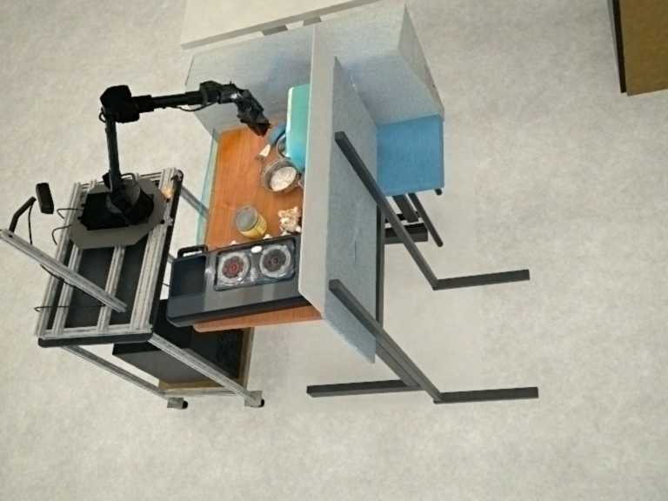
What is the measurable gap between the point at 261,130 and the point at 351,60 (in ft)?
0.979

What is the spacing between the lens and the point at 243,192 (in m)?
1.998

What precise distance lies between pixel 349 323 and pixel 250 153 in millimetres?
636

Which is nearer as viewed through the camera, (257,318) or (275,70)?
(257,318)

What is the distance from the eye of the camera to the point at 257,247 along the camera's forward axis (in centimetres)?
184.6

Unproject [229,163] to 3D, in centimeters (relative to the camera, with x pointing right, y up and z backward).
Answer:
(-28.4, 23.7, -206.4)

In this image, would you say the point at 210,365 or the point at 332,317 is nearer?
the point at 332,317

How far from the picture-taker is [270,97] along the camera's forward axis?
2.120 meters

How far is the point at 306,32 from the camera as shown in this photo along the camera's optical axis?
6.600 feet

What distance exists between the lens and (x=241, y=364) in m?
2.385

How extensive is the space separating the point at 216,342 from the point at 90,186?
57.6 centimetres

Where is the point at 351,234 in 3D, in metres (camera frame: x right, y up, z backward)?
(0.041, 0.037, -1.749)

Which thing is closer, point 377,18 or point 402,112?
point 377,18

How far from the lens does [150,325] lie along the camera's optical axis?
1.894 meters

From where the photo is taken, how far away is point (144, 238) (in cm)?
203.7

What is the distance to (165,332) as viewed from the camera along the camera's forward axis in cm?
216.8

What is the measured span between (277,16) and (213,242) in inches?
28.19
